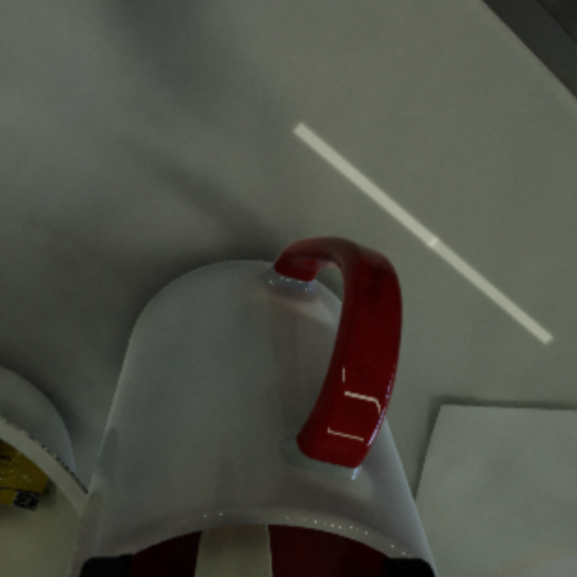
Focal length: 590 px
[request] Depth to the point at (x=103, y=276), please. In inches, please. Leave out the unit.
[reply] 8.4
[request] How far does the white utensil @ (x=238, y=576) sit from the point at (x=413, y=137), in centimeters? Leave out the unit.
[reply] 14.4
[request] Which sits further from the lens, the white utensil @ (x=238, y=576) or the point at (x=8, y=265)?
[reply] point at (x=8, y=265)
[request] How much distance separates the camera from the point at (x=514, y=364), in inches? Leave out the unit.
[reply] 9.8
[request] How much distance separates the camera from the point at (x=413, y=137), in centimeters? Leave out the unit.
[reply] 19.7
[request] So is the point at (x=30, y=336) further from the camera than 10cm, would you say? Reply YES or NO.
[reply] YES
